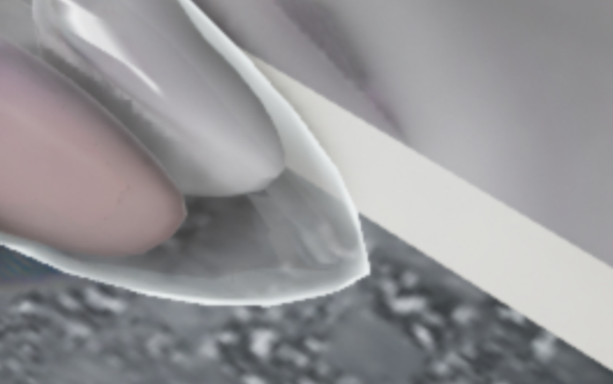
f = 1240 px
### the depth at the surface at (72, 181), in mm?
approximately 257 mm

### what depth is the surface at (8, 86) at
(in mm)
approximately 258 mm

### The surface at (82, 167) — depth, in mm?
approximately 255 mm

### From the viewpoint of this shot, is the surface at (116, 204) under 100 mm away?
no

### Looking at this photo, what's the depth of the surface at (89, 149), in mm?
approximately 255 mm

